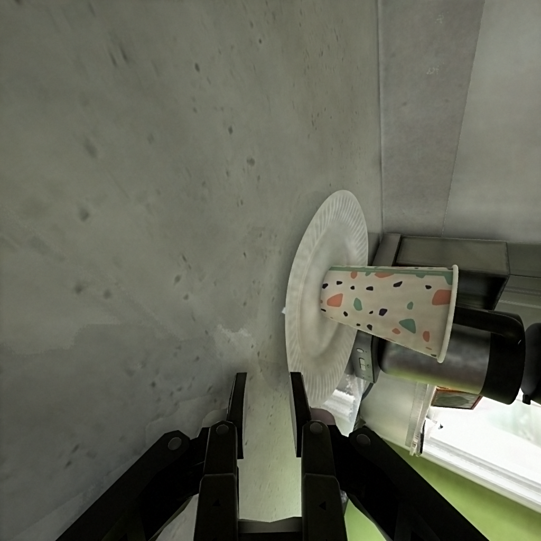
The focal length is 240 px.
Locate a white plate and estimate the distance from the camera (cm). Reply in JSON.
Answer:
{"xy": [339, 239], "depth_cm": 28.1}

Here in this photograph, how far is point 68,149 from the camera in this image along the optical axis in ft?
0.238

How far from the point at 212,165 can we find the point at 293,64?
0.107m

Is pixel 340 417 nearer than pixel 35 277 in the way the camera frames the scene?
No

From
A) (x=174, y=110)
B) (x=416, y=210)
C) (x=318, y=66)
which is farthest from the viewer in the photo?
(x=416, y=210)

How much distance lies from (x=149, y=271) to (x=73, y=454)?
0.225 feet

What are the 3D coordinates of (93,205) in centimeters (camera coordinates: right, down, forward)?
(-5.9, -2.1, 8.0)

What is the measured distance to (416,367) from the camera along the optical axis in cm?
36.8

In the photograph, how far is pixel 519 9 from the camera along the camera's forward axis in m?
0.257

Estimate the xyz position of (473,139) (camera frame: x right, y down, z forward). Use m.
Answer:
(0.295, -0.191, 0.351)

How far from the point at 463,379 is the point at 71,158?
0.468 metres

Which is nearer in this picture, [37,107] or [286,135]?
[37,107]

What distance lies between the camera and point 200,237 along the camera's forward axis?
0.118 metres

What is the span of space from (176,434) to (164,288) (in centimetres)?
6.1

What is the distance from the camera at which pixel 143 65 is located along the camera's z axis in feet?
0.284

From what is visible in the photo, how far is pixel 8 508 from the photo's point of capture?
7.2 cm

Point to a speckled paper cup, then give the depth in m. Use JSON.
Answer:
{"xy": [383, 307], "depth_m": 0.213}

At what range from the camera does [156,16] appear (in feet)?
0.288

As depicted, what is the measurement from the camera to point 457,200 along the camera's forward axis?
16.52 inches
